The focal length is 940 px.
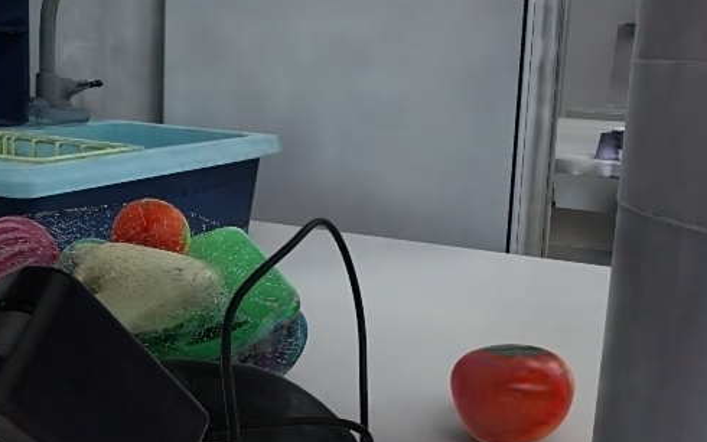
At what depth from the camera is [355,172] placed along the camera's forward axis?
1086mm

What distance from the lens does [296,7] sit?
3.528 feet

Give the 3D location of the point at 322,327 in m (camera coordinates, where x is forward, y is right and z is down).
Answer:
(0.667, -0.023, 0.075)

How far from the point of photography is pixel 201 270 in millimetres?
486

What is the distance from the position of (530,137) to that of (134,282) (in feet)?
2.025

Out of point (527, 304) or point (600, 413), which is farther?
point (527, 304)

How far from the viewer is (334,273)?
83.2 centimetres

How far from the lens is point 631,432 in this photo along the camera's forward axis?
18.3 centimetres

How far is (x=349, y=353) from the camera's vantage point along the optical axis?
0.613 m

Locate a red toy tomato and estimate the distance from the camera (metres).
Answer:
(507, 409), 0.458 metres

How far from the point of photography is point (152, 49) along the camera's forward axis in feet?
3.811

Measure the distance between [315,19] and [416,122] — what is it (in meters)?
0.168

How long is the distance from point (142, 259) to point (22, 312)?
0.337 metres

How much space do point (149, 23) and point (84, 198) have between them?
0.523 m

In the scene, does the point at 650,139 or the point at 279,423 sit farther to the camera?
the point at 279,423

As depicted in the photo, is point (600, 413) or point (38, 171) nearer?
point (600, 413)

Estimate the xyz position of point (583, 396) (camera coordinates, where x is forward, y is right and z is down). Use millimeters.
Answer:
(564, 135, 103)

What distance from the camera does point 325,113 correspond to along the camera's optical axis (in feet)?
3.564
